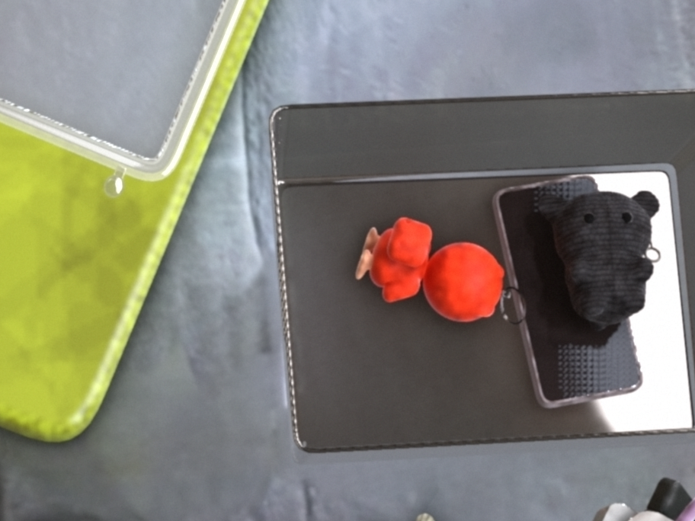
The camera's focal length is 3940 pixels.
need distance the red figure keychain at <450, 289> to the black plush animal keychain at <607, 268>
A) 5cm
B) 3cm
C) 10cm
-> C) 10cm
From this vantage point, how far off is the black plush animal keychain at <607, 268>?
A) 128cm
B) 237cm
-> B) 237cm
Please compute the straight-line distance between point <560, 179> and point <472, 304>.
A) 37cm
B) 20cm
C) 6cm
D) 11cm
-> D) 11cm
